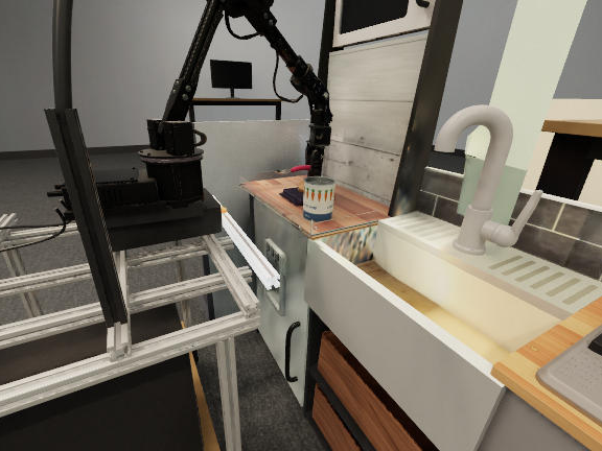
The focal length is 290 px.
Question: Find the real distance, not the image one, between the tap spout at (488,175) and pixel (78,302). Give it in inches. Number only.
Answer: 54.2

Question: Find the real distance, not the image one, between the tap lever at (499,237) and the soup can at (316,211). Give it in inches. Number only.
Answer: 11.7

Question: Find the real distance, not the image one, between pixel (348,419) and pixel (68,6). Give it in inches. Number only.
Answer: 27.7

Question: Find the real distance, not the image one, between pixel (235,396) and pixel (594,376). Give it in inches. Number only.
Answer: 14.8

Question: Find the real distance, not the image one, between pixel (148,328) and pixel (533,365). Give it in inches. Number only.
Answer: 18.1

